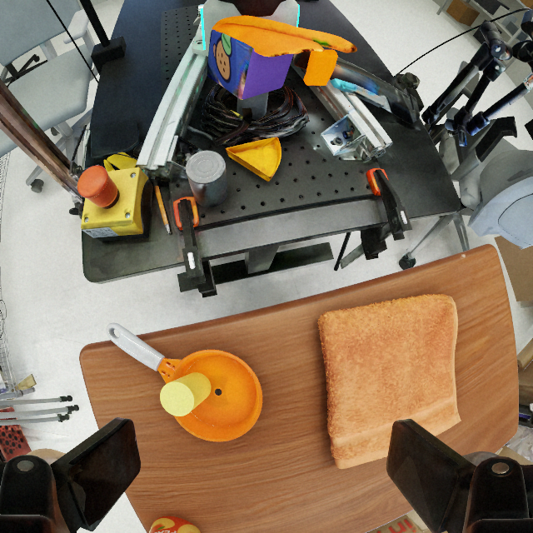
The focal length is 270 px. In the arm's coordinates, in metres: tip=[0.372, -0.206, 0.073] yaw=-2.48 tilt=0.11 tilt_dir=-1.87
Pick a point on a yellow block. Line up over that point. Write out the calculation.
Yellow block: at (191, 396)
Going straight down, the gripper lands at: (250, 368)
Offset right in the picture ≈ -0.048 m
Offset up in the picture ≈ -0.018 m
Picture right, in the arm's axes = (cos(yaw), sin(yaw)) = (cos(-2.48), sin(-2.48)) = (-0.789, -0.614)
Picture up, in the arm's axes = (-sin(yaw), cos(yaw)) = (0.614, -0.789)
Move = offset right · picture right + offset up · picture up = -0.048 · (-0.789, -0.614) + (-0.018) · (0.614, -0.789) = (0.027, 0.044) m
Target = tip + move = (0.372, -0.206) + (0.027, 0.044) = (0.399, -0.162) m
Length of the move = √(0.027² + 0.044²) = 0.052 m
Already lined up (within 0.02 m)? 0.052 ≥ 0.02, so no
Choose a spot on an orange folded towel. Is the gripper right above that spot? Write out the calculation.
Orange folded towel: at (371, 361)
Going straight down, the gripper lands at: (250, 368)
Offset right in the picture ≈ 0.123 m
Offset up in the picture ≈ -0.003 m
Picture right, in the arm's axes = (cos(yaw), sin(yaw)) = (cos(-2.48), sin(-2.48)) = (-0.789, -0.614)
Picture up, in the arm's axes = (-sin(yaw), cos(yaw)) = (0.614, -0.789)
Move = offset right · picture right + offset up · picture up = 0.123 · (-0.789, -0.614) + (-0.003) · (0.614, -0.789) = (-0.099, -0.073) m
Target = tip + move = (0.372, -0.206) + (-0.099, -0.073) = (0.273, -0.279) m
Length of the move = √((-0.099)² + (-0.073)²) = 0.123 m
Lined up (within 0.02 m)? 0.123 ≥ 0.02, so no
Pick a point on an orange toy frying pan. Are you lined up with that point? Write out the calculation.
Orange toy frying pan: at (215, 415)
Going straight down, the gripper lands at: (250, 368)
Offset right in the picture ≈ -0.036 m
Offset up in the picture ≈ -0.056 m
Picture right, in the arm's axes = (cos(yaw), sin(yaw)) = (cos(-2.48), sin(-2.48)) = (-0.789, -0.614)
Picture up, in the arm's axes = (-sin(yaw), cos(yaw)) = (0.614, -0.789)
Move = offset right · picture right + offset up · picture up = -0.036 · (-0.789, -0.614) + (-0.056) · (0.614, -0.789) = (-0.006, 0.066) m
Target = tip + move = (0.372, -0.206) + (-0.006, 0.066) = (0.366, -0.140) m
Length of the move = √((-0.006)² + 0.066²) = 0.066 m
Lined up (within 0.02 m)? 0.066 ≥ 0.02, so no
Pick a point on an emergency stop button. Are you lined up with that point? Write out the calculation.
Emergency stop button: at (131, 194)
Going straight down, the gripper lands at: (250, 368)
Offset right in the picture ≈ -0.139 m
Offset up in the picture ≈ 0.178 m
Picture right, in the arm's axes = (cos(yaw), sin(yaw)) = (cos(-2.48), sin(-2.48)) = (-0.789, -0.614)
Picture up, in the arm's axes = (-sin(yaw), cos(yaw)) = (0.614, -0.789)
Move = offset right · picture right + offset up · picture up = -0.139 · (-0.789, -0.614) + 0.178 · (0.614, -0.789) = (0.219, -0.055) m
Target = tip + move = (0.372, -0.206) + (0.219, -0.055) = (0.591, -0.261) m
Length of the move = √(0.219² + (-0.055)²) = 0.226 m
Lined up (within 0.02 m)? 0.226 ≥ 0.02, so no
